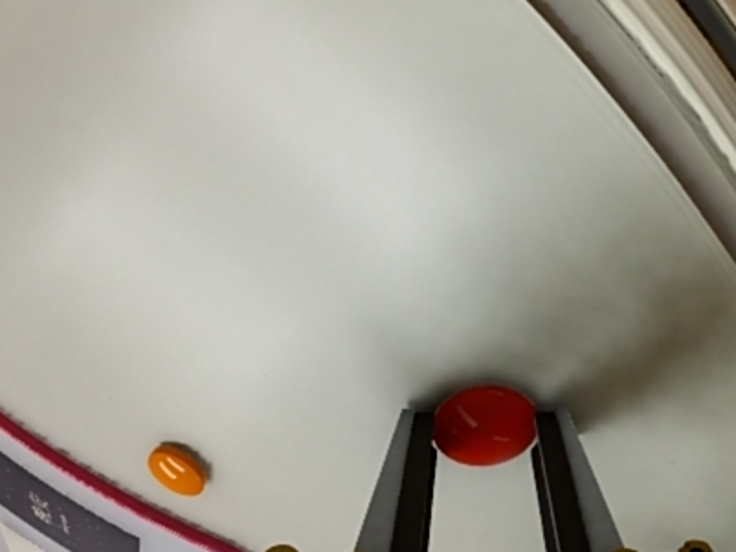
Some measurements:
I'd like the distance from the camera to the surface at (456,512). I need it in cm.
20.3 cm, roughly.
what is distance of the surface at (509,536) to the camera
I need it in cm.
Somewhere near 20.6 cm.
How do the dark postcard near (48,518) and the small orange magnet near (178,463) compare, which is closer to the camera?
The small orange magnet is closer.
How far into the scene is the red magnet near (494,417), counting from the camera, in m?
It's 0.161 m away.
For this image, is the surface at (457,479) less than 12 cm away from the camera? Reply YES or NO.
NO
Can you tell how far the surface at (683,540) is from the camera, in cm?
Its depth is about 19.6 cm.
